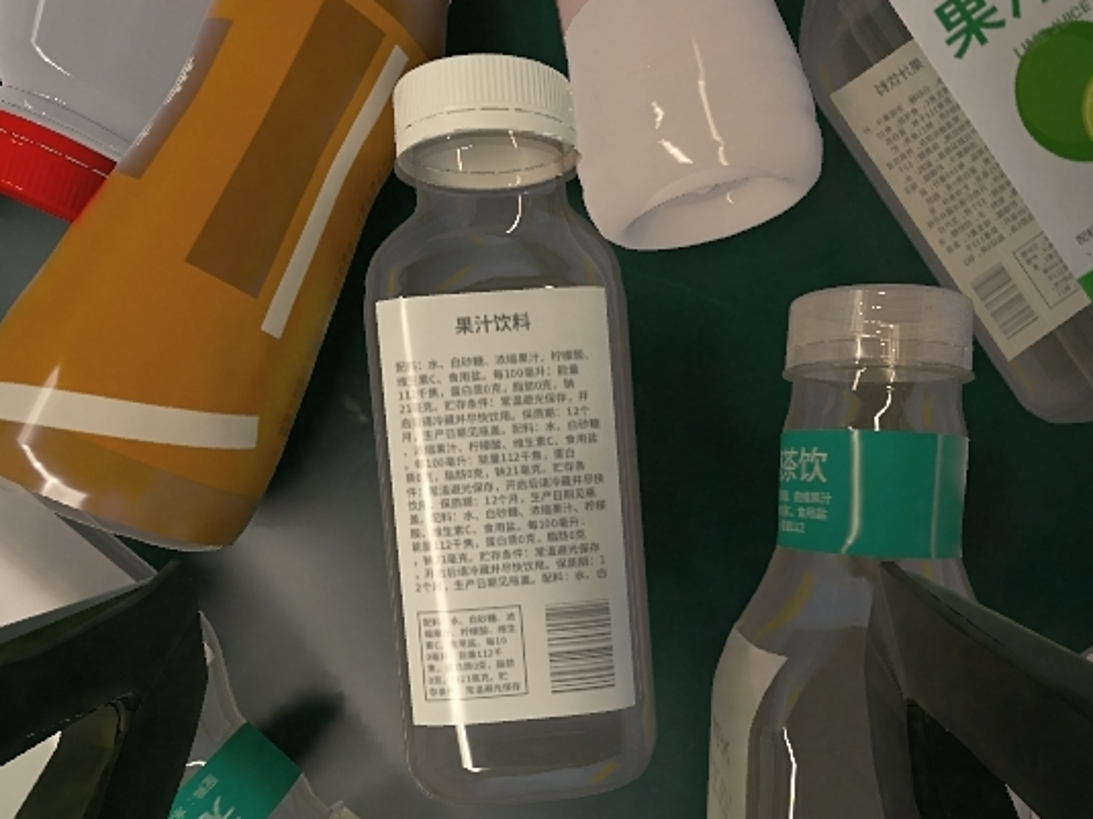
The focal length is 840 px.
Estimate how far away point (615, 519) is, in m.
0.169
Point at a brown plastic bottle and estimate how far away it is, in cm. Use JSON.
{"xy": [188, 358], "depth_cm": 16.5}
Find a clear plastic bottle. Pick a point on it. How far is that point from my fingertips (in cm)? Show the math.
Where the fingertips would meet: at (535, 628), depth ≈ 9.4 cm
Clear plastic bottle: at (493, 325), depth ≈ 16.3 cm
Forward = object depth - fingertip depth = 16.3 - 9.4 = 6.9 cm
Right of the fingertips ≈ -1.5 cm
Down from the fingertips ≈ -4.8 cm
Straight-line distance = √(forward² + right² + down²) = √(6.9² + (-1.5)² + (-4.8)²) = 8.5 cm
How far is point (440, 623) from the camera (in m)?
0.166
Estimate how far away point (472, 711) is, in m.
0.167
